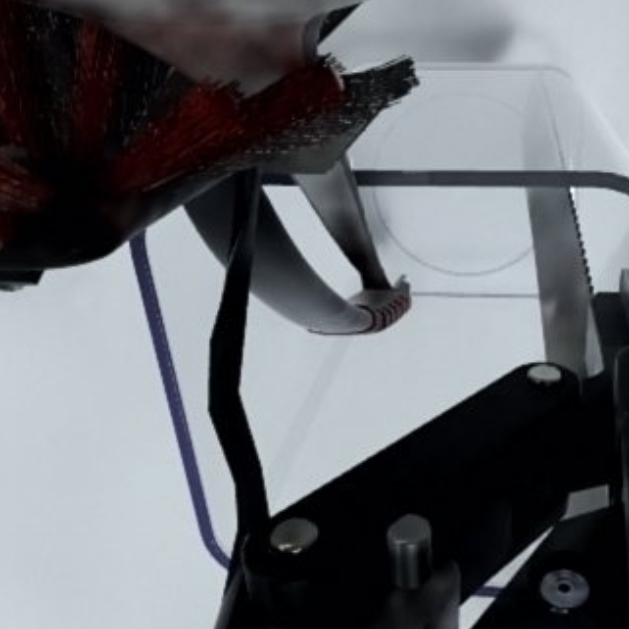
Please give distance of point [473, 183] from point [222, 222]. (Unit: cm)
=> 4.7
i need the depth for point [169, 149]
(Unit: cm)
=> 7.1
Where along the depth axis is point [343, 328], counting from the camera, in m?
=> 0.218
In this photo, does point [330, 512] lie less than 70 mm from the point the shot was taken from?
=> No
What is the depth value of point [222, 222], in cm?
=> 14.8
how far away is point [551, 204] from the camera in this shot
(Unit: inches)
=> 9.1
